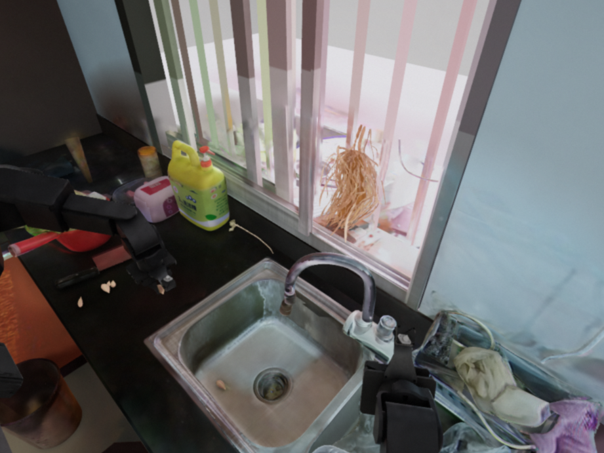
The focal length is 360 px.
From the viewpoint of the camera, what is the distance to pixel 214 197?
115.0cm

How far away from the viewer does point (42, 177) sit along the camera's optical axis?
801 mm

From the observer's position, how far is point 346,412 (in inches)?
32.18

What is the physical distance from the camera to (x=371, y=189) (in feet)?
3.29

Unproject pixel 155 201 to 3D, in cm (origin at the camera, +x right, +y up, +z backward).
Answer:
(-50.0, 8.4, -123.8)

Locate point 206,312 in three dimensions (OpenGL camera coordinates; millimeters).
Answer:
(-262, -235, -989)

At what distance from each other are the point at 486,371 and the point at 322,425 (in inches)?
13.46

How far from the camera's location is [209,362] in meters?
1.05

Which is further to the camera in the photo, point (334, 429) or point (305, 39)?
point (334, 429)

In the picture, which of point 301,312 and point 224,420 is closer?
point 224,420

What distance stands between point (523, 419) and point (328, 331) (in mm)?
505

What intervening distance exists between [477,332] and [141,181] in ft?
4.23

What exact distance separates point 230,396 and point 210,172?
649 millimetres

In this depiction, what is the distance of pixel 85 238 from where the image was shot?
1102mm

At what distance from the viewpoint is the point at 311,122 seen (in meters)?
0.80

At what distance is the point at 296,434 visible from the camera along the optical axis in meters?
0.91

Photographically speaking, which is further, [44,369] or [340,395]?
[44,369]
